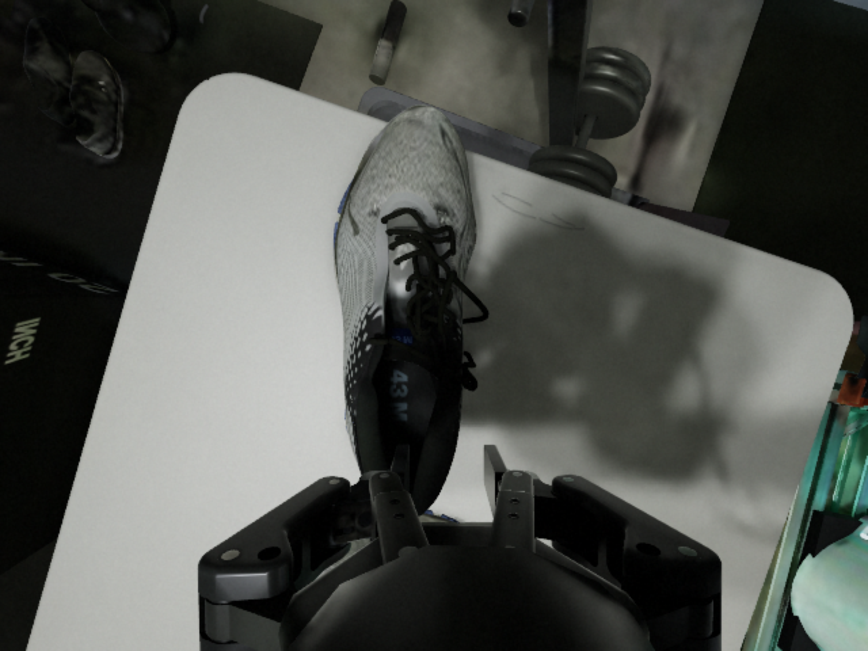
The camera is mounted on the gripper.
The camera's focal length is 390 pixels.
(1) From the fingertips, how far forward (along the gripper axis) is the grey shoe @ x=404, y=200? I need it in mm.
Solution: ~69 millimeters
(2) Relative to the gripper's current aim, how far over and up or down is the grey shoe @ x=404, y=200? I need it in mm.
Solution: left by 26 millimeters / up by 151 millimeters
(3) Give the lateral move that would center the gripper on the spot at pixel x=747, y=478. I need it in mm.
Solution: right by 275 millimeters
(4) What's the spacing between the jaw tips and the spot at pixel x=479, y=505? I need it in mm.
Solution: ~169 millimeters
(5) Can you tell me how I should move the hand, sideways, vertically and forward or back, to get to the spot at pixel x=444, y=274? I need it in mm.
Solution: left by 0 millimeters / up by 100 millimeters / forward by 54 millimeters
